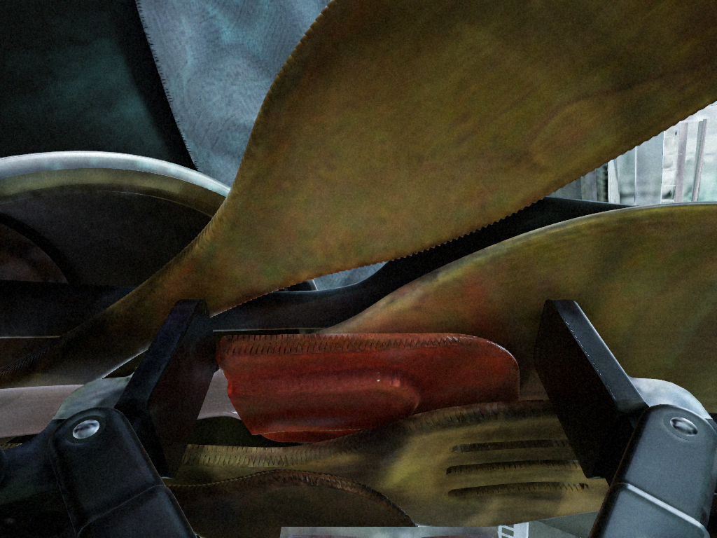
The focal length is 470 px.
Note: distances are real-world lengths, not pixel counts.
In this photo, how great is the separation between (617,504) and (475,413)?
0.07 m

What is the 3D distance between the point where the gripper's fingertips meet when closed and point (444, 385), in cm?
3.0

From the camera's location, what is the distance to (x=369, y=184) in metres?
0.10

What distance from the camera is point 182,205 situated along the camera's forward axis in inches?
4.54

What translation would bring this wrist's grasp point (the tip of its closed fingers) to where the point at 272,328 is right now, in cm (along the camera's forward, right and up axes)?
(1.1, -3.1, -0.9)

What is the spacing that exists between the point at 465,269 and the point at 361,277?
0.28 metres

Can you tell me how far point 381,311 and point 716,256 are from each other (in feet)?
0.26

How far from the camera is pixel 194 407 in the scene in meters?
0.11

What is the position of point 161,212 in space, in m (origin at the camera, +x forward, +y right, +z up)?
(0.130, -0.055, 0.016)

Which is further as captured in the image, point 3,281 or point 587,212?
point 3,281

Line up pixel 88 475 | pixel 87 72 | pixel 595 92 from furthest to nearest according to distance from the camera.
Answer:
pixel 87 72 → pixel 595 92 → pixel 88 475

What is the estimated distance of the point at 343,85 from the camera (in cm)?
8.7

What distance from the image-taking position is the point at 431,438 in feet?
0.43

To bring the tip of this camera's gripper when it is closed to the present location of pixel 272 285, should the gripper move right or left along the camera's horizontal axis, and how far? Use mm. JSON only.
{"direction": "left", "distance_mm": 26}

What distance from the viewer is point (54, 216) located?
0.18 metres

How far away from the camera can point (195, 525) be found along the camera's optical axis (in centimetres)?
13.8

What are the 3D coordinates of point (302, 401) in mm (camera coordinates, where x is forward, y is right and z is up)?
(127, -15, -36)

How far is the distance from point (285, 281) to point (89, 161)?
0.05 m

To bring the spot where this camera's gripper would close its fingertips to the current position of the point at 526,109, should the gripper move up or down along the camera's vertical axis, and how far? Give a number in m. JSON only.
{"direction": "up", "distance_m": 0.041}

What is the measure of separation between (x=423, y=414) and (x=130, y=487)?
82 millimetres

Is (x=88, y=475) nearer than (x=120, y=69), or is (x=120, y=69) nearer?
(x=88, y=475)

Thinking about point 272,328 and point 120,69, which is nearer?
point 272,328

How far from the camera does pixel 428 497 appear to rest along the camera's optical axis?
152 millimetres

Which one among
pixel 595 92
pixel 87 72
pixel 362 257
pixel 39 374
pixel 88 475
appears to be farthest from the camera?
pixel 87 72

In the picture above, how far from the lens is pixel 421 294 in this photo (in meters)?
0.13

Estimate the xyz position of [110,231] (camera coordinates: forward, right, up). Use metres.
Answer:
(0.173, -0.092, 0.014)

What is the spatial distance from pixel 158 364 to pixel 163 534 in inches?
1.68
